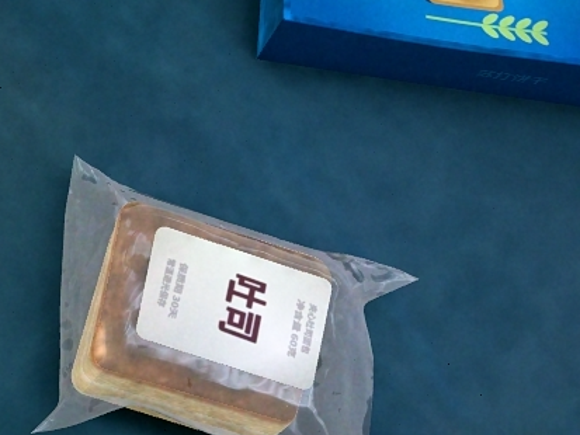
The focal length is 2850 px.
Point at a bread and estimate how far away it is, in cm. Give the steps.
Location: (181, 336)
Opposite edges: (60, 295), (371, 351)
Size in the image = sqrt((371 - 60)^2 + (351 - 295)^2) = 316 px
Real size: about 12.5 cm
Distance = focal length * real size / size in the image = 2850 * 12.5 / 316 = 112.7 cm
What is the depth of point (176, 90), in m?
1.18
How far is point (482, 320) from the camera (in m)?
1.19
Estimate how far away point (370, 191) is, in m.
1.19
